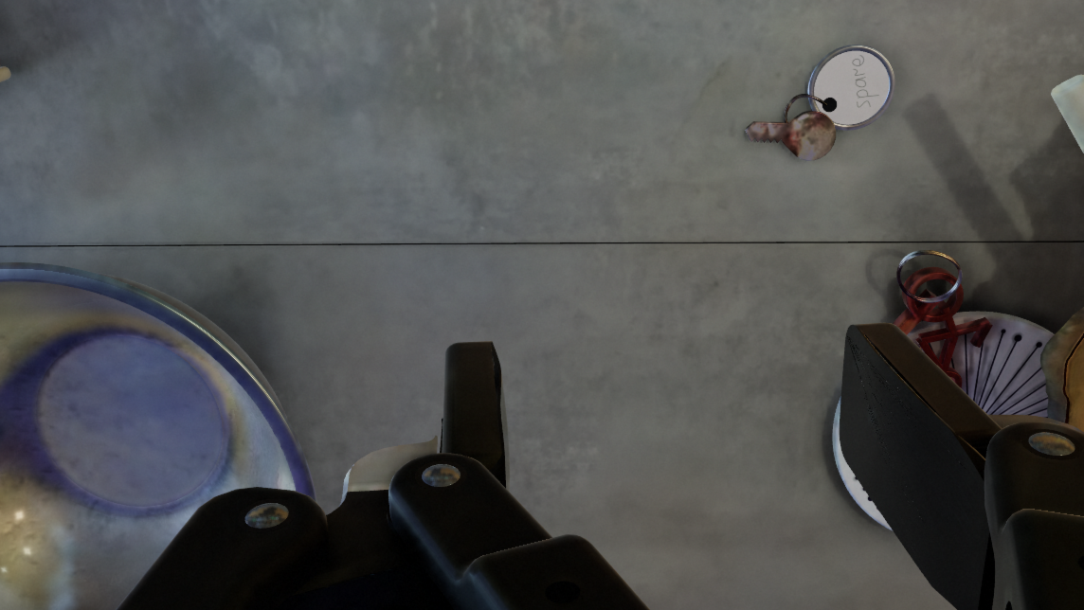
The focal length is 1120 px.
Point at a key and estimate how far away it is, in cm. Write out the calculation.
Pixel: (869, 86)
Edge pixels: (786, 146), (885, 56)
Size in the image = sqrt((885 - 786)^2 + (146 - 56)^2) = 134 px
Physical size ≈ 4.7 cm
Distance = focal length * physical size / size in the image = 1120 * 4.7 / 134 = 39.3 cm
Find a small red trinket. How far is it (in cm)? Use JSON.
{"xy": [914, 312], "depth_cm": 43.1}
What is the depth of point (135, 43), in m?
0.431
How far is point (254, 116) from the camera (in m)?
0.437
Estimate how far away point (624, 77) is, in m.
0.421
